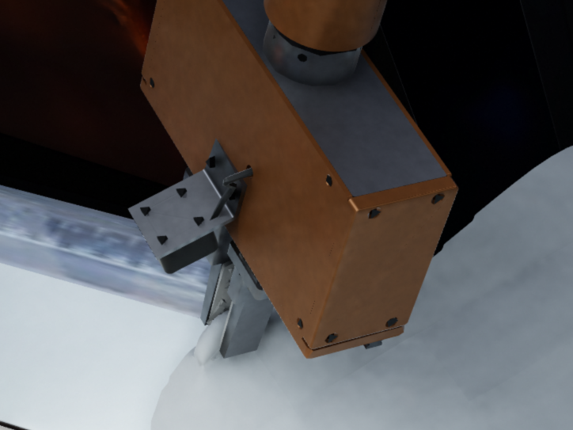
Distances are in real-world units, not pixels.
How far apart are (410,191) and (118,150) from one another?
81.9cm

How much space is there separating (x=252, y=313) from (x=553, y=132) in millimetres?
999

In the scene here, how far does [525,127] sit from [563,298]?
0.950 metres

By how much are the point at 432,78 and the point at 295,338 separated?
112.0 centimetres

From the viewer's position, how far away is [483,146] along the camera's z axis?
1843 mm

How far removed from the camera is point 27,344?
967 millimetres

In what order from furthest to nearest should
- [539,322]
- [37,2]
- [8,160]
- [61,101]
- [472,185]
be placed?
[472,185], [8,160], [61,101], [37,2], [539,322]

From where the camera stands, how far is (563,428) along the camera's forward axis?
0.870 m

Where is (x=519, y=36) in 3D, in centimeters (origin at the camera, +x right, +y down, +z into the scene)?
(21.0, -16.1, 189.2)

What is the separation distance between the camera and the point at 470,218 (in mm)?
1809

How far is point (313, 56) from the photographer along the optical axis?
2.503 ft

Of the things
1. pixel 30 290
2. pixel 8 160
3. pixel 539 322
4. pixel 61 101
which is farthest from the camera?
pixel 8 160

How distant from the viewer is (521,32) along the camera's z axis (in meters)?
1.894

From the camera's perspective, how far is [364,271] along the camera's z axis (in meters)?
0.764

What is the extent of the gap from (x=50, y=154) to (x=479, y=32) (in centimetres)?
47.5

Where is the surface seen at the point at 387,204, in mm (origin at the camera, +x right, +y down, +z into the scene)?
(36, -4, 739)

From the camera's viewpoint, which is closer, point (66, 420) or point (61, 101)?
point (66, 420)

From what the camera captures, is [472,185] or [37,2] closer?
[37,2]

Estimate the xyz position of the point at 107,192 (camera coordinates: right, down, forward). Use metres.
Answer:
(-0.135, -0.017, 1.583)

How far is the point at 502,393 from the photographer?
0.885 metres

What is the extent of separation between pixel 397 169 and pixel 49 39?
707 mm

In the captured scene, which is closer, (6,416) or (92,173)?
(6,416)

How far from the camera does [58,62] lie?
1.450m
